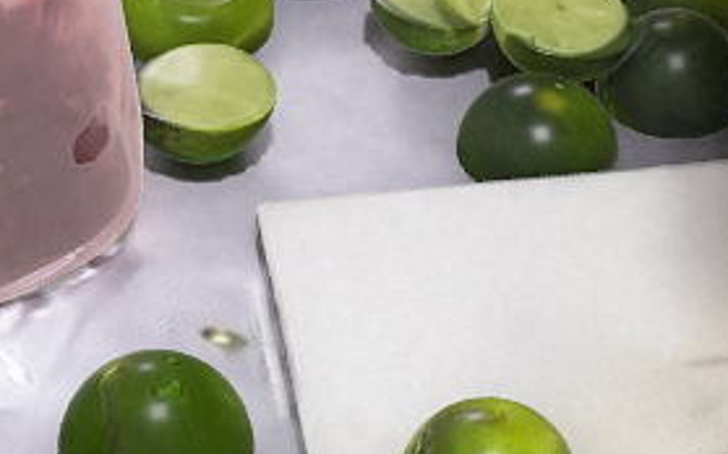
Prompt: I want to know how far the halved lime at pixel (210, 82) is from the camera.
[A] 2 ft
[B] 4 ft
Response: [B]

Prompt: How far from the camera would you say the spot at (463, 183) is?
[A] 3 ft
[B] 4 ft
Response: [B]

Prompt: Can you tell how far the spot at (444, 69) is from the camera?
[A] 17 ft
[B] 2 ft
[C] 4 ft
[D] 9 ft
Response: [C]

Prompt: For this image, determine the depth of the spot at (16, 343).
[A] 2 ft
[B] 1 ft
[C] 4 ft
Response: [C]

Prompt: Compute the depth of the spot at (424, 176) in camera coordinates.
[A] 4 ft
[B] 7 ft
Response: [A]

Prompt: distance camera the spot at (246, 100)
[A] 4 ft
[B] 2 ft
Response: [A]

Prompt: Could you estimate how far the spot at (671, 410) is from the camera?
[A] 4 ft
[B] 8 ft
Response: [A]

